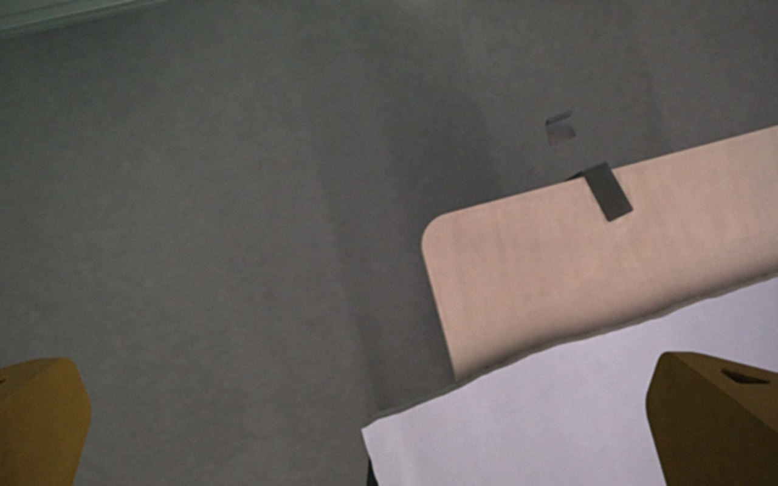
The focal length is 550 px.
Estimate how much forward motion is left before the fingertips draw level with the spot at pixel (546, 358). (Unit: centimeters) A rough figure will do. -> About 22 cm, forward only.
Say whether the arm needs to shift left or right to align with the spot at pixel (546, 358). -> That's right.
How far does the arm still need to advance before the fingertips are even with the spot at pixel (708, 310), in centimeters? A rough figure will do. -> 24 cm from the fingertips.
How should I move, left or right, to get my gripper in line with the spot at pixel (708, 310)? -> Easy: right.
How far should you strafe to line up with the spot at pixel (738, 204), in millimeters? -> 278 mm right.
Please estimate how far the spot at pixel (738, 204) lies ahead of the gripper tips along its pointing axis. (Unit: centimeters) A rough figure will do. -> 30 cm in the pointing direction.
